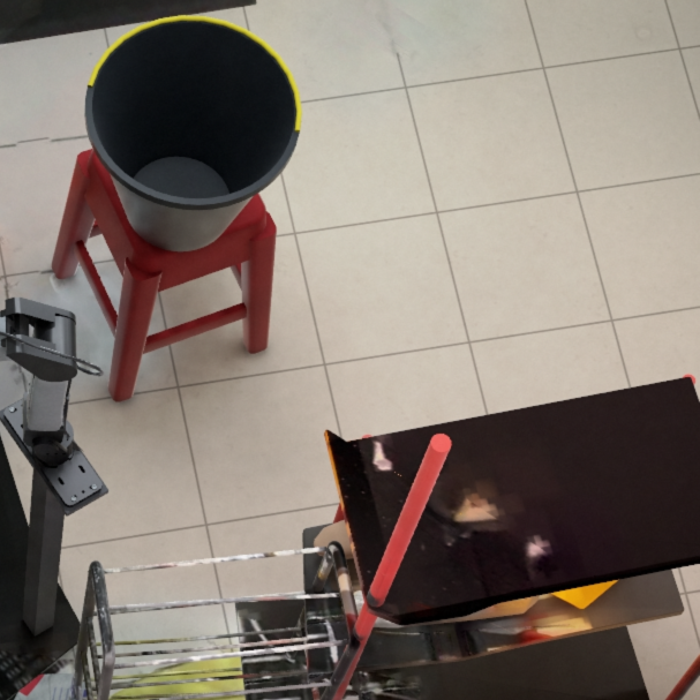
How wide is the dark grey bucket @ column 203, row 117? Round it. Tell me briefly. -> Approximately 0.4 m.
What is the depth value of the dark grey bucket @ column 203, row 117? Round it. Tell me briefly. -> I'd estimate 4.8 m.
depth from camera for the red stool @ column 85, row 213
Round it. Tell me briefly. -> About 5.1 m from the camera.
